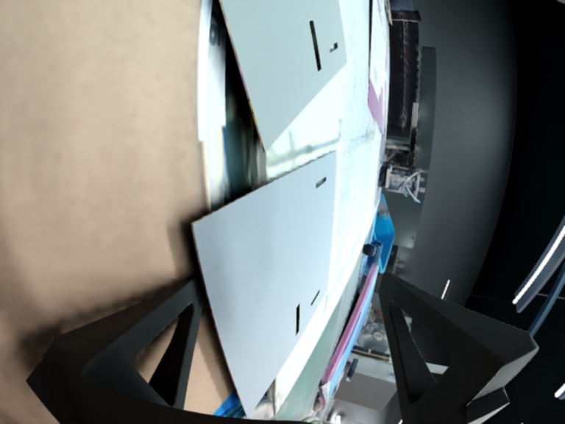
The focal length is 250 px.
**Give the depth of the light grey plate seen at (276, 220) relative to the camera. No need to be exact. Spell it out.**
sixteen centimetres

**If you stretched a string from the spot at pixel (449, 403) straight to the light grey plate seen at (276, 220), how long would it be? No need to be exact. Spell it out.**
thirteen centimetres

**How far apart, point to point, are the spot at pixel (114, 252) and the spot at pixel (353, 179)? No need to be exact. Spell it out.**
thirty-eight centimetres

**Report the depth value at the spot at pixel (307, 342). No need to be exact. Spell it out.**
thirty-three centimetres

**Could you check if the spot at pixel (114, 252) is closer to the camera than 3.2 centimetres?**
nope

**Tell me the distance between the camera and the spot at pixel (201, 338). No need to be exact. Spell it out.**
twelve centimetres

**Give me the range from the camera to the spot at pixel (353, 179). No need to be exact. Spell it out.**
forty centimetres

